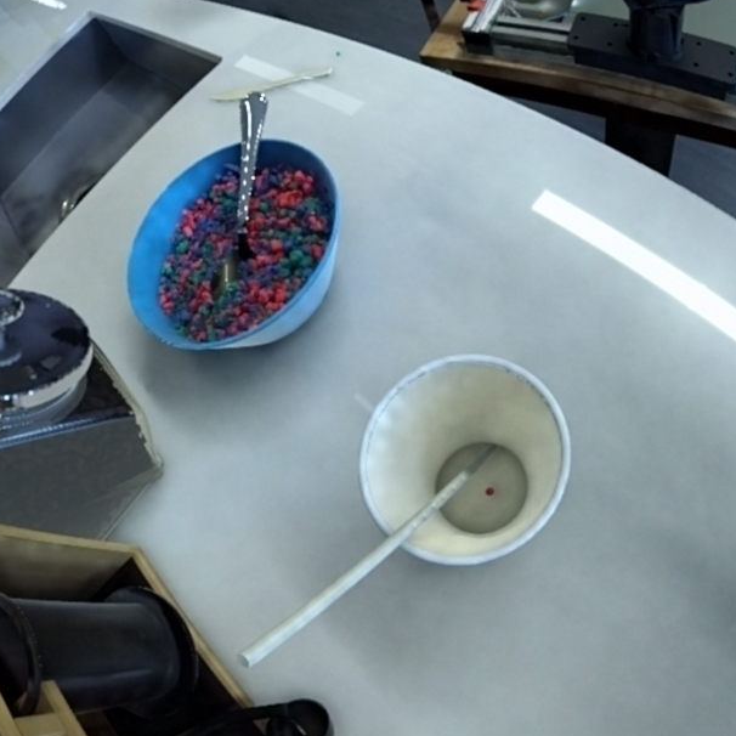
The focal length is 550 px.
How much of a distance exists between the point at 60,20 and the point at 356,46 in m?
0.812

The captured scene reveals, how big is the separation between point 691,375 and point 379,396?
0.205 metres

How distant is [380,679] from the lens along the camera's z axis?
298 mm

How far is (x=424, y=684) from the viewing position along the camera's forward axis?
0.952 ft

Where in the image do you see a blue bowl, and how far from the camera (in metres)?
[169, 205], 0.410 metres

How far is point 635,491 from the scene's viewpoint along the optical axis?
0.963 ft

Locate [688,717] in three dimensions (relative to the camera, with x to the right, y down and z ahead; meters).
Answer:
(0.189, 0.205, 0.236)

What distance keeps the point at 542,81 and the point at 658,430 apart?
0.486 m

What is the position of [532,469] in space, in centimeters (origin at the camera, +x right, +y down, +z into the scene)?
(9.0, 5.6, 28.8)

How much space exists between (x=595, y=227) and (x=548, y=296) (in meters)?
0.065

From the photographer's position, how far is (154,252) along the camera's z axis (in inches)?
16.03

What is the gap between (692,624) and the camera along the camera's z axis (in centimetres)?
25.6

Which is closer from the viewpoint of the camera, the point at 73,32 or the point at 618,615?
the point at 618,615

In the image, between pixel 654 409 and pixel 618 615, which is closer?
pixel 618 615

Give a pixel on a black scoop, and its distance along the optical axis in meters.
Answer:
(305, 732), 0.292 meters

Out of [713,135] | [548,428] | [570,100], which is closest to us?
[548,428]

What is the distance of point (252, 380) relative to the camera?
396 mm

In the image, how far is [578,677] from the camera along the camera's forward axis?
267 millimetres

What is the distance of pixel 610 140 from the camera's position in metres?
0.651
